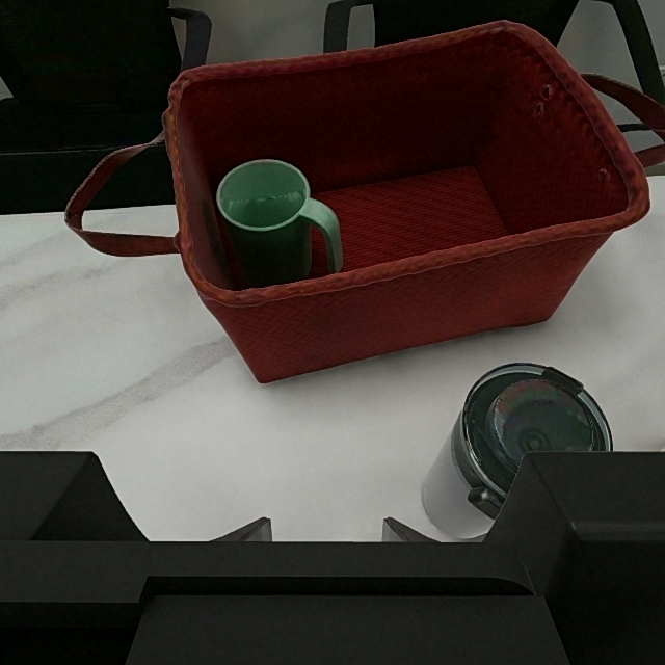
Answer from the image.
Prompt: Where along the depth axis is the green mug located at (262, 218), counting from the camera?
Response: The depth is 53.8 cm.

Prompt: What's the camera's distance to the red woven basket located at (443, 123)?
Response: Somewhere near 56.8 cm.

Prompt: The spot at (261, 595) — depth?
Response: The spot at (261, 595) sits about 3.6 cm away.

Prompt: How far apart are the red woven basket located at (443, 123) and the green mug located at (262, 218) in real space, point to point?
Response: My estimate is 23.5 cm.

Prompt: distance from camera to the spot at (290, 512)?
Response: The camera is 43.6 cm from the spot at (290, 512).

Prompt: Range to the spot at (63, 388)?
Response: Approximately 49.4 cm.

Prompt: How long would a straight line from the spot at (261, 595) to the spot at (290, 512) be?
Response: My estimate is 42.4 cm.

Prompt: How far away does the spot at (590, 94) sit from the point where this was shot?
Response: Its depth is about 43.7 cm.

